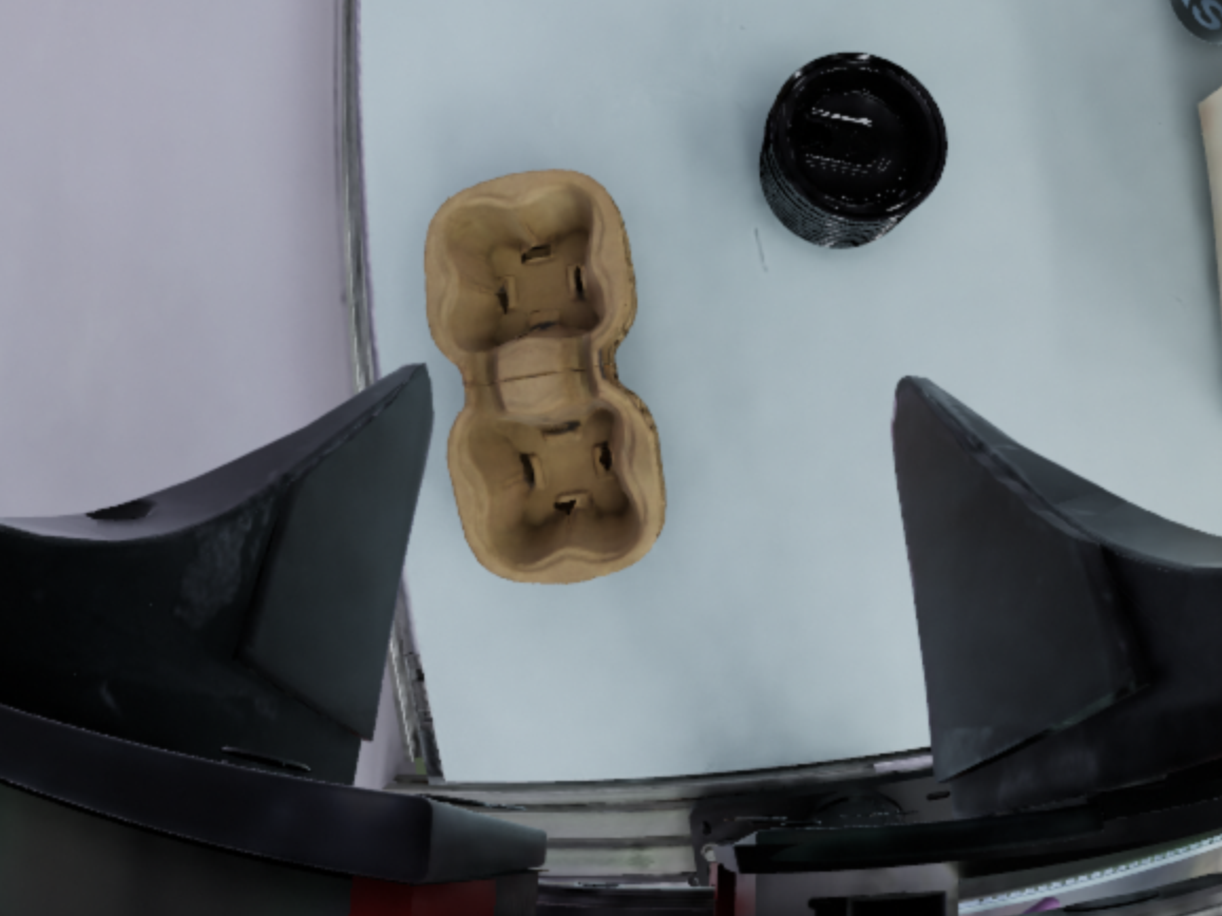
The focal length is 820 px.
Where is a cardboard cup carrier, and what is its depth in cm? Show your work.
Location: (513, 513)
Opposite edges: (508, 175), (570, 584)
Span in the image = √((570 − 508)² + (584 − 175)²) = 414 px
Actual span ≈ 21.5 cm
Depth = focal length × actual span / span in the image = 820 × 21.5 / 414 = 42.6 cm
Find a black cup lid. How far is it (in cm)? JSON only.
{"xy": [885, 127], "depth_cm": 40.3}
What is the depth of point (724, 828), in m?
0.459
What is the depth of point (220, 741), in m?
0.078
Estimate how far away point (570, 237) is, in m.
0.455
